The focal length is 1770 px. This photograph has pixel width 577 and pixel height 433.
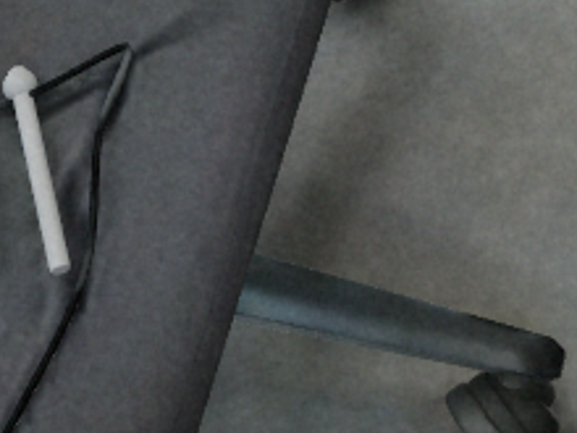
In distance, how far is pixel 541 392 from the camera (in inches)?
44.55

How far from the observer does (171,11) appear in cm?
75.5

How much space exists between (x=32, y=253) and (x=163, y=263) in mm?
56

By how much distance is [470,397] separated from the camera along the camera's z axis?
1.15 metres

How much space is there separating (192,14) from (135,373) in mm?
155

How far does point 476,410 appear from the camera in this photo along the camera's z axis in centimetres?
114.1

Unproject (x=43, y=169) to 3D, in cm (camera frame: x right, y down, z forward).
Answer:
(-10.2, -2.0, 73.3)

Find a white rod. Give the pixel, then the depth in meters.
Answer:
[51,229], 0.720 meters

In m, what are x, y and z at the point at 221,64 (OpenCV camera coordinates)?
(-0.028, -0.064, 0.747)

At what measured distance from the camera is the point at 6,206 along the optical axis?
2.442 feet

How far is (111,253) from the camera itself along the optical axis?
28.67 inches

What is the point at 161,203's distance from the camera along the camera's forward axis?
2.401 feet

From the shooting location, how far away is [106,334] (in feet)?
2.36

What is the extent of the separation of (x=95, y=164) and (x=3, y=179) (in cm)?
4.5
